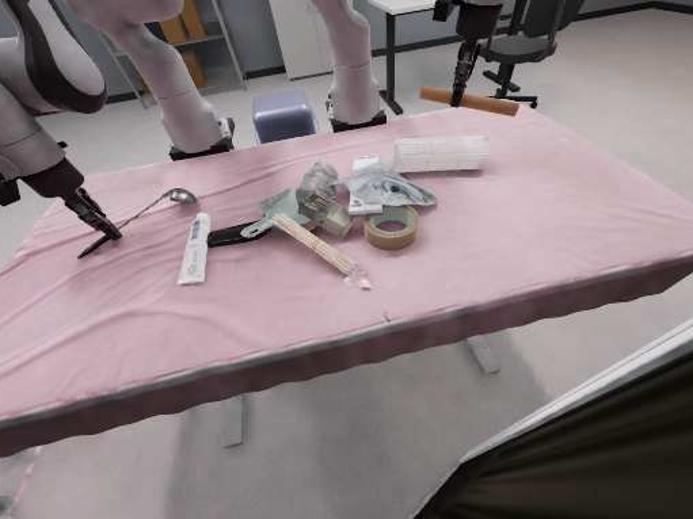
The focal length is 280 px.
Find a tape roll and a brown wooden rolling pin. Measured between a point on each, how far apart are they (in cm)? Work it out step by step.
Tape roll: at (380, 239), depth: about 51.6 cm
Brown wooden rolling pin: at (473, 105), depth: about 62.3 cm
Offset in the image plane: about 38.7 cm
Depth offset = 62.3 - 51.6 = 10.7 cm
Straight-line distance = sqrt(offset in the image plane^2 + depth offset^2) = sqrt(38.7^2 + 10.7^2) = 40.2 cm
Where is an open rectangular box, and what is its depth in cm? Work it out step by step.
Position in the image: (338, 218)
Edges: (303, 199), (349, 228)
Size in the image = sqrt((349 - 303)^2 + (228 - 199)^2) = 54 px
True size: about 10.9 cm
Distance from the camera = focal length * true size / size in the image = 280 * 10.9 / 54 = 56.5 cm
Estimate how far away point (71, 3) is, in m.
0.596
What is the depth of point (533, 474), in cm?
28.2
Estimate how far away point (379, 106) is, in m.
0.873
